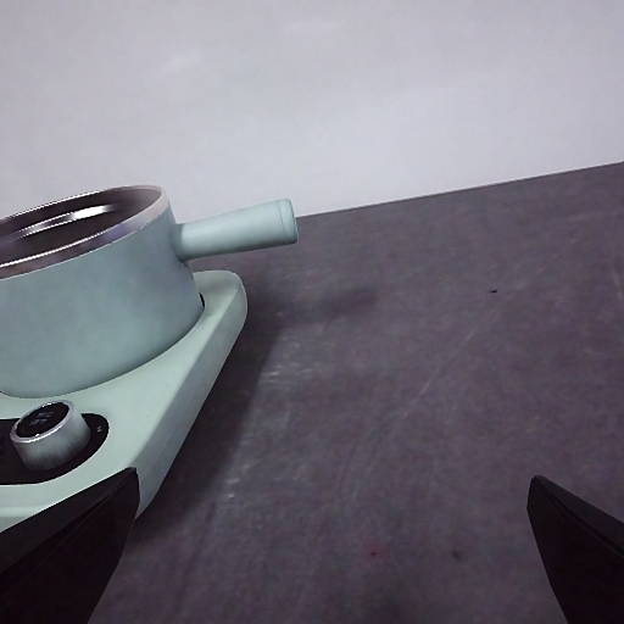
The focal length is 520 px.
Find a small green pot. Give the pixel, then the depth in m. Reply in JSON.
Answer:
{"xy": [132, 283], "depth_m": 0.315}

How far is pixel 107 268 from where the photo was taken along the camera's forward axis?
0.302 metres

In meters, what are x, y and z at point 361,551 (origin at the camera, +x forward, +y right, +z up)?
(0.245, 0.023, -0.114)

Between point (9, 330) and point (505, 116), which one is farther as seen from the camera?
point (505, 116)

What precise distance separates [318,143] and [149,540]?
53.3 centimetres

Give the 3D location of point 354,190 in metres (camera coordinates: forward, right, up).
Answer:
(0.699, 0.057, 0.164)

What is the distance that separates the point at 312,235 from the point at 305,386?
0.312 m

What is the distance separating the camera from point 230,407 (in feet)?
1.201

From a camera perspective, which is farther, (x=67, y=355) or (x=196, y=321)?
(x=196, y=321)

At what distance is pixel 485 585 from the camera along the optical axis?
0.717 ft

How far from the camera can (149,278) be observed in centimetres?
32.4

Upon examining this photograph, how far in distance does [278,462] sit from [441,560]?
0.365 feet

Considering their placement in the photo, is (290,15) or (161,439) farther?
(290,15)

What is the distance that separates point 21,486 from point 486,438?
243mm

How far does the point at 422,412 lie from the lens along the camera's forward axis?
32.0 centimetres

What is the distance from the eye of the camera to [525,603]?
0.684ft

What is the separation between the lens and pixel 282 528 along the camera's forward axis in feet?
0.873

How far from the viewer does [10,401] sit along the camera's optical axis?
326mm
